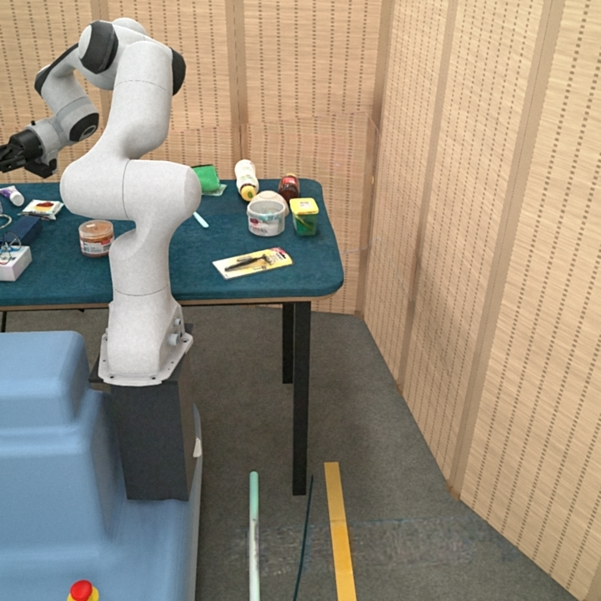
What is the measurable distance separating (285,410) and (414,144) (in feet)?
3.20

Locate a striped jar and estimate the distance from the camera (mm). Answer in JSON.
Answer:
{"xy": [90, 248], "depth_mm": 1812}

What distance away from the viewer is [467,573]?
6.274ft

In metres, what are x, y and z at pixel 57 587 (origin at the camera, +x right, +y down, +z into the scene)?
(-0.493, 0.581, 1.469)

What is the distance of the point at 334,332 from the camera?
9.490 feet

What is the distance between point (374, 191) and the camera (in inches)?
106.71

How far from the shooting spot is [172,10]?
2496 mm

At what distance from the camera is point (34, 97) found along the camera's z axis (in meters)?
2.65

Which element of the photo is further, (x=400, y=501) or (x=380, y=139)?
(x=380, y=139)

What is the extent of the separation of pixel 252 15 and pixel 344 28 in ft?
1.04

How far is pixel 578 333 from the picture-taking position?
1.62 meters

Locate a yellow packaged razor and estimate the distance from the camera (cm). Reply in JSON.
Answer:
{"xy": [279, 259], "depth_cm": 181.7}

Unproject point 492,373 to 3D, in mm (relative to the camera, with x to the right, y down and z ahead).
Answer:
(497, 189, 1878)

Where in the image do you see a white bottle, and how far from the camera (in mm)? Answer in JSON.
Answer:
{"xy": [245, 170], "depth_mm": 2202}

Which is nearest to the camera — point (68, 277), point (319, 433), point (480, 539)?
point (68, 277)

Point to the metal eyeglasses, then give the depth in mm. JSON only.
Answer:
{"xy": [14, 243], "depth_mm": 1756}

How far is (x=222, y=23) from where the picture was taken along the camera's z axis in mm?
2502

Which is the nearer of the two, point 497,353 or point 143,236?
point 143,236

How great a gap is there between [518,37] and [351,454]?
1.31m

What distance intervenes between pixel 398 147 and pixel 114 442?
1357mm

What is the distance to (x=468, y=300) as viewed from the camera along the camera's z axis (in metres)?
1.94
